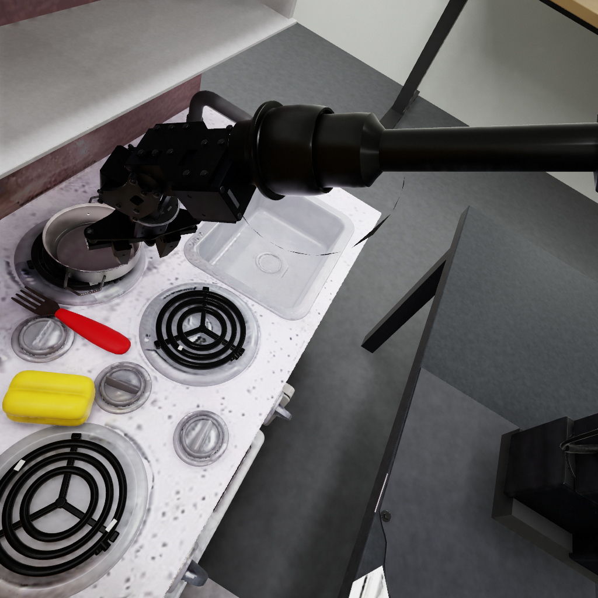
What's the distance to the knob at (203,438) from the camera position? Report lengths in cm. Reply in plain English.
=> About 38.9cm from the camera.
Can you tell how far the spot at (214,228) is from the camera? Report lengths in cm. Reply in plain English.
=> About 55.3cm from the camera.
how far between the knob at (203,438) and the red handled utensil at (92,330)
Report lengths in cm. Reply in plain English.
=> Estimated: 16.0cm.
How far is the red handled utensil at (92,330) beyond the spot at (41,383) as seen from the camera? Report lengths in cm. Reply in plain English.
=> Just about 6.1cm.
what is distance between the yellow block at (44,401) and the spot at (497,271)
Report lengths in cm. Reply in plain English.
=> Estimated: 69.7cm.
I'd like the distance from the camera to the spot at (421,258). Report lengths in cm. Reply in plain English.
=> Looks like 145.6cm.
